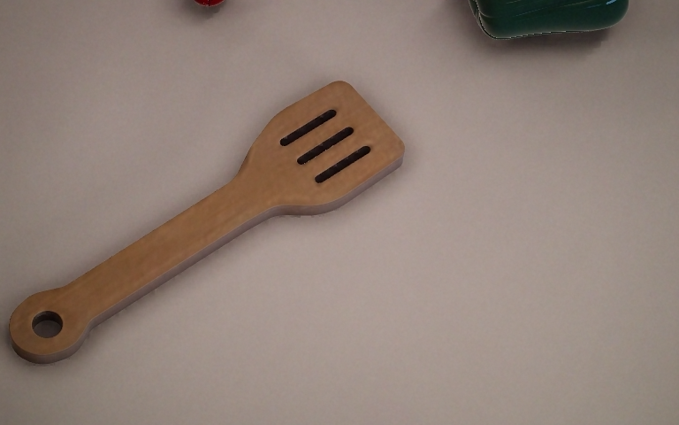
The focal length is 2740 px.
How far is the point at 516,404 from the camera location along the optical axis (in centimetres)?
87.2

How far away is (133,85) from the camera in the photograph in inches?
36.38

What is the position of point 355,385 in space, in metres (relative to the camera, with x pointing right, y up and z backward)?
(0.005, -0.055, -0.872)

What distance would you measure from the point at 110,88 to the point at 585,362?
0.607ft

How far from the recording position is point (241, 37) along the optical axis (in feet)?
3.072

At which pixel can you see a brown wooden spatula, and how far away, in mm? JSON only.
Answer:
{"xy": [265, 190], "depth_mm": 898}

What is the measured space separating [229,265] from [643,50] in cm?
16.6

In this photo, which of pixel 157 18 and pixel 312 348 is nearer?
pixel 312 348

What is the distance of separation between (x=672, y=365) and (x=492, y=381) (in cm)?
5.9

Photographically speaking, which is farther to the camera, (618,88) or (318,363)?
(618,88)

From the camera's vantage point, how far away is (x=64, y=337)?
2.843ft

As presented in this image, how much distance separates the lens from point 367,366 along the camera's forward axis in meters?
0.876

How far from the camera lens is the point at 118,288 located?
877 millimetres

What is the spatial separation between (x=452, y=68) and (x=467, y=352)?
109mm

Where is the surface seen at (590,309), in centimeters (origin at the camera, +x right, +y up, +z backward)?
(8.1, -3.1, -89.1)

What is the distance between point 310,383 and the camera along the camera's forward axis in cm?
87.1

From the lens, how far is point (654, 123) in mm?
929
